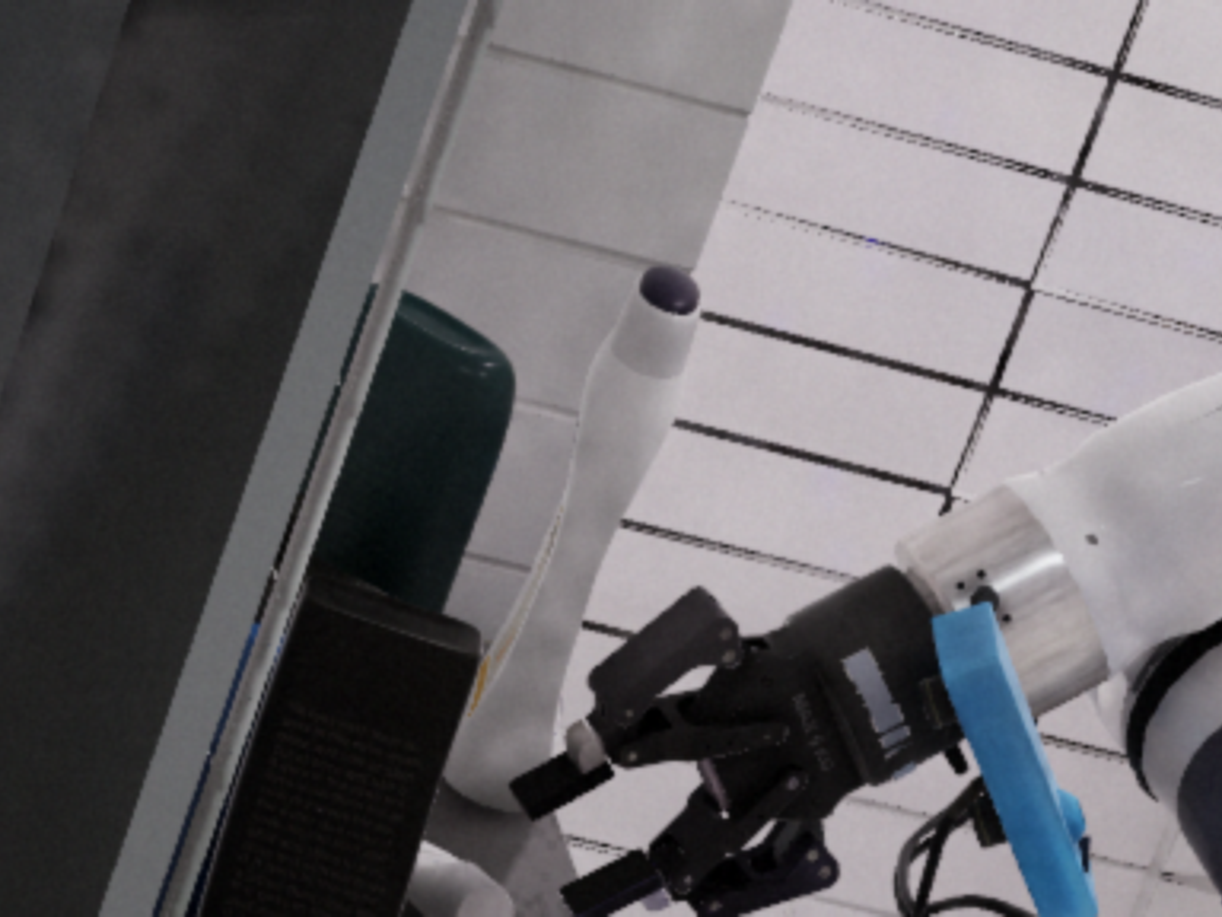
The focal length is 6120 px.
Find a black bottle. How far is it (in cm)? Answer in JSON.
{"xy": [345, 730], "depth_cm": 218.0}
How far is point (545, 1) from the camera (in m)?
2.551
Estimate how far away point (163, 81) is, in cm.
241.4
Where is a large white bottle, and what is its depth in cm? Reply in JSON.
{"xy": [501, 721], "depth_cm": 246.2}
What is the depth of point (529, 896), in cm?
242.1
